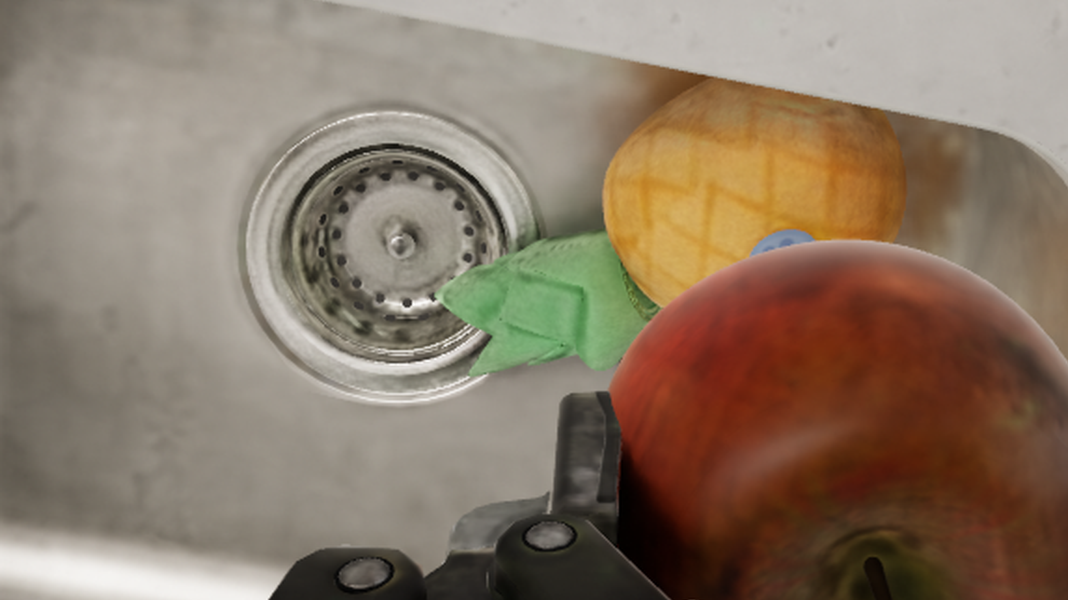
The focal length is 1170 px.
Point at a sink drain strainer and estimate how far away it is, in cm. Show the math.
Pixel: (418, 204)
Endpoints: (349, 342), (434, 156)
Size in pixels = √((434 - 349)² + (342 - 156)²) = 205 px
Real size ≈ 8.2 cm
Depth = focal length · real size / size in pixels = 1170 · 8.2 / 205 = 46.8 cm
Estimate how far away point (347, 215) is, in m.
0.465
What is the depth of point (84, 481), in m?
0.459
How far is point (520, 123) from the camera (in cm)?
42.8
